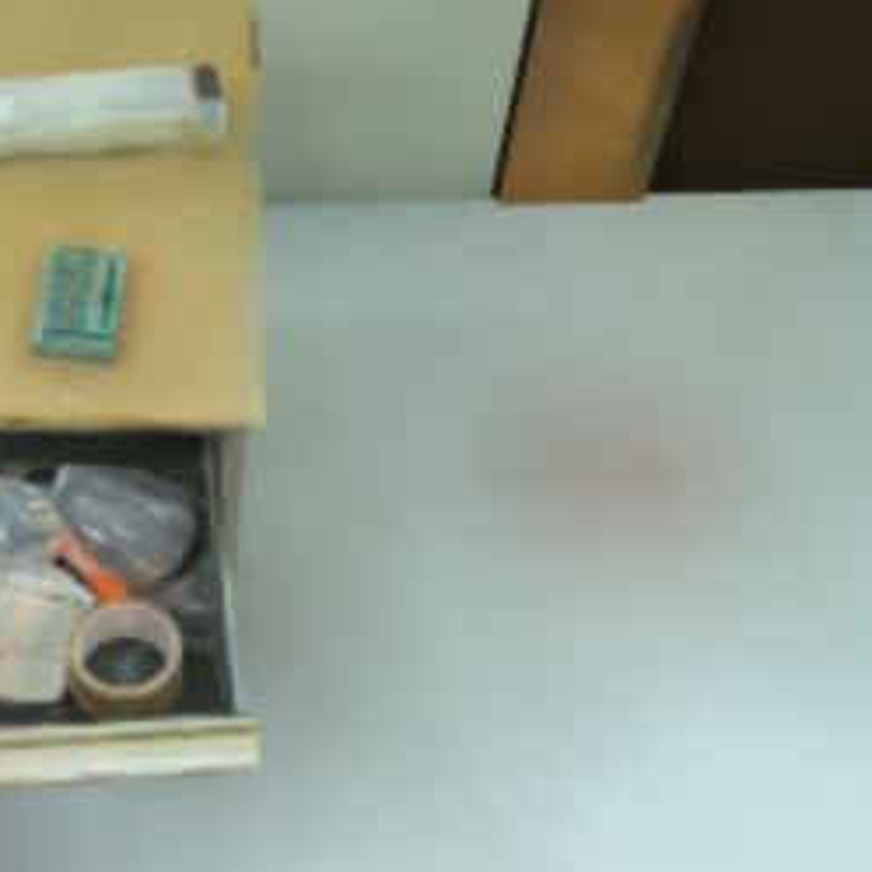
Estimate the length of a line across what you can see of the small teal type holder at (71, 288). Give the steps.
Actual size ≈ 7.0 cm
Edges: (38, 298), (118, 310)
Size in the image = √((118 - 38)² + (310 - 298)²) = 81 px
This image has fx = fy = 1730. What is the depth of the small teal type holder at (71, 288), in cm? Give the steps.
Distance from the camera = focal length · actual size / size in the image = 1730 · 7.0 / 81 = 149.5 cm
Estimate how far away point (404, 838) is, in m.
1.876
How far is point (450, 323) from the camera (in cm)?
235.5
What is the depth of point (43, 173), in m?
1.631
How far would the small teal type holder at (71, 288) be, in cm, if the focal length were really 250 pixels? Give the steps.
Distance from the camera = focal length · actual size / size in the image = 250 · 7.0 / 81 = 21.6 cm
